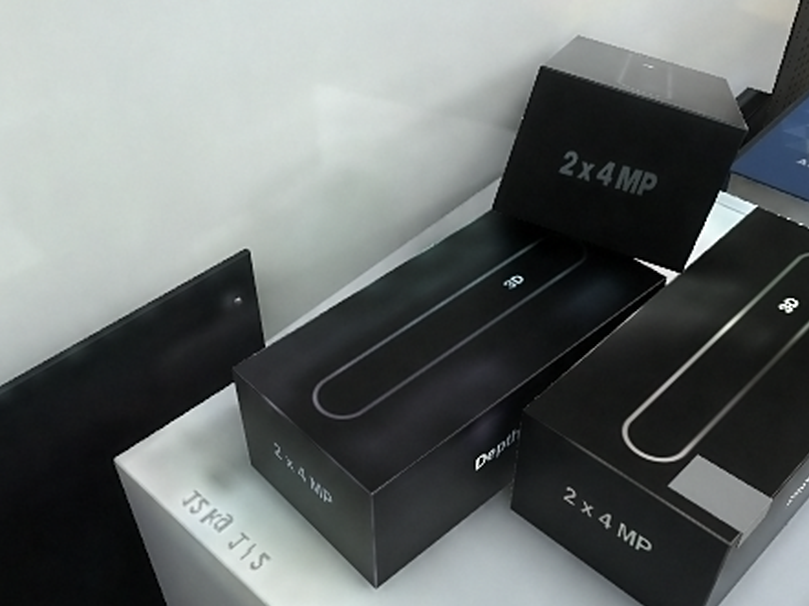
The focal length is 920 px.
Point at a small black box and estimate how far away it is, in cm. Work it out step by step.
Location: (592, 119)
Edges: (523, 115), (722, 183)
Apparent size = sqrt((722 - 523)^2 + (183 - 115)^2) = 210 px
Real size: about 10.0 cm
Distance from the camera = focal length * real size / apparent size = 920 * 10.0 / 210 = 43.8 cm
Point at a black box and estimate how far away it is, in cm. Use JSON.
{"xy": [670, 390], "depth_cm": 41.0}
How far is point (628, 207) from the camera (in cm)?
45.9
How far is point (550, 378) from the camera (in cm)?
43.5
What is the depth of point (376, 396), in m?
0.420
